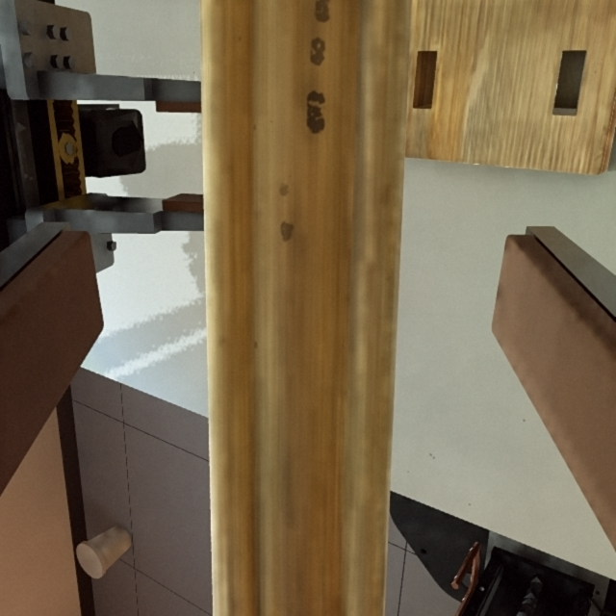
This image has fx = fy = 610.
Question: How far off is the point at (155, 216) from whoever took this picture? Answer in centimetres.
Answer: About 18.1 centimetres

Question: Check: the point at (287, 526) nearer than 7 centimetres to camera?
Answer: No

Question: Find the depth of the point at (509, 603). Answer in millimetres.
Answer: About 854 millimetres

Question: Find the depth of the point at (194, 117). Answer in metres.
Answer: About 0.518 metres

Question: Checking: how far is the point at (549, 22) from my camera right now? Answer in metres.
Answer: About 0.333 metres

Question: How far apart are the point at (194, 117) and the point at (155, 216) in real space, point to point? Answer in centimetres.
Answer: About 36.6 centimetres

